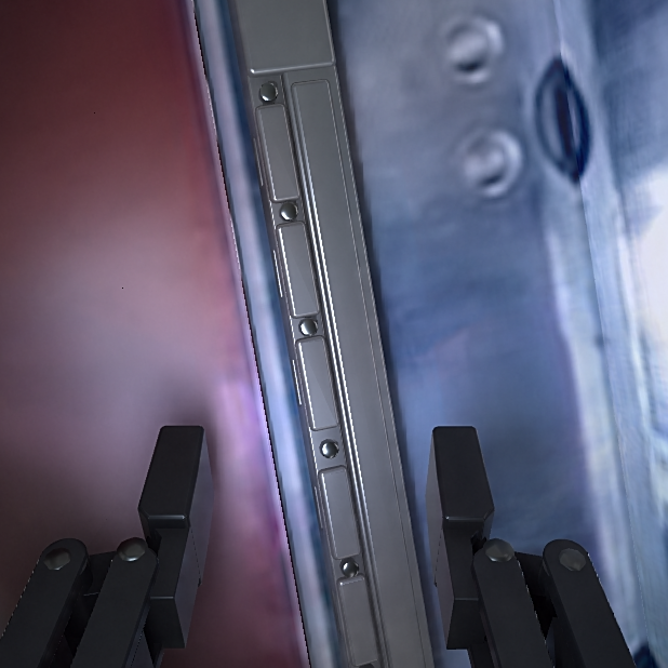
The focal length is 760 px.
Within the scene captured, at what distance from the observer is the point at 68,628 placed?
0.364 feet

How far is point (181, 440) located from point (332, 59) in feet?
0.259

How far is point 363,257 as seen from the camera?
0.499 feet

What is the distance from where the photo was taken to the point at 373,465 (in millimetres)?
154

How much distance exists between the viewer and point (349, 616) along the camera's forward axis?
154 mm

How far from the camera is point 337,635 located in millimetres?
165

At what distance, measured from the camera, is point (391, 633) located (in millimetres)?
156

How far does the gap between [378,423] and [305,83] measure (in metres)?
0.069

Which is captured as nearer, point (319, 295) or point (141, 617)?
point (141, 617)

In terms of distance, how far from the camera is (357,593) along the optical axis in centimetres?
15.5

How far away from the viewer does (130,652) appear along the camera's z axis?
0.319 feet

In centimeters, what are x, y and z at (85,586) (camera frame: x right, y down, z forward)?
(-3.5, 3.6, 10.8)

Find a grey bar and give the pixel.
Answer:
(272, 78)

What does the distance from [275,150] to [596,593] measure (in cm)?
9.6

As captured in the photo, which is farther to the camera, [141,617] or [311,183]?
[311,183]

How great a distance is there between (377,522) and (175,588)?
0.190ft

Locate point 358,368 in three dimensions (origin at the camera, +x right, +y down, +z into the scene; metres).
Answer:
(0.005, 0.007, 0.152)
